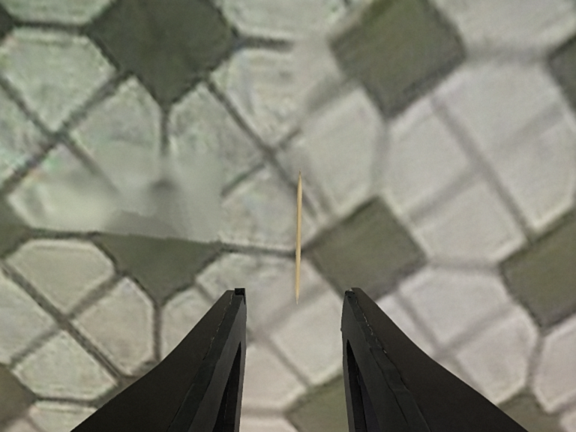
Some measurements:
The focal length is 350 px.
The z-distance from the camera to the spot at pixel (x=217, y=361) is 6.2 centimeters.
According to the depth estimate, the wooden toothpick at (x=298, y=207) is 15.1 centimeters from the camera.
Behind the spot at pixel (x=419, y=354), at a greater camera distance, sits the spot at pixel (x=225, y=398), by 2.0 centimeters.
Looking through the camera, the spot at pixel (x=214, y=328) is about 7.5 centimeters away.
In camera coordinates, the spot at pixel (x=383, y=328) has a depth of 7.4 centimeters.
